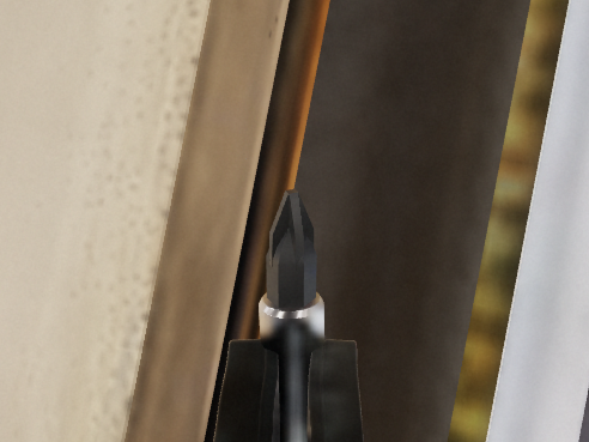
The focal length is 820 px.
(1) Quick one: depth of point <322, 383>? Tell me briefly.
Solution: Point <322, 383> appears at a camera distance of 11.1 cm.
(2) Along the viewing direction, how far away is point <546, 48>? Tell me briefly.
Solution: The z-distance from the camera to point <546, 48> is 19.8 cm.
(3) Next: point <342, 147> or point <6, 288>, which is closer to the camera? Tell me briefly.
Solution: Point <342, 147> and point <6, 288> differ in depth, and the closer of them is point <6, 288>.
